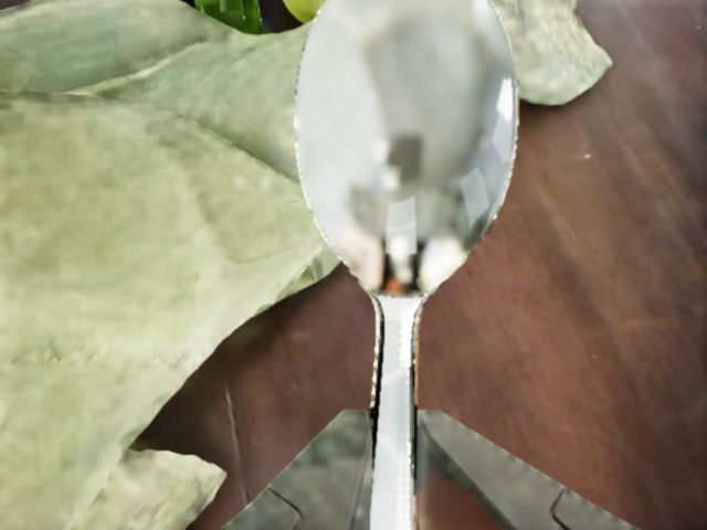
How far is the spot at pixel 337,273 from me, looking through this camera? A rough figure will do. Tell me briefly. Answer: Maybe 0.29 m.
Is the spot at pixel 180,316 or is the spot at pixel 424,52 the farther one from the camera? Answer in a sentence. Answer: The farther one is the spot at pixel 180,316.
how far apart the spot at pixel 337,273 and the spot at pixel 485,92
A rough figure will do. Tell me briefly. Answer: About 0.21 m apart.
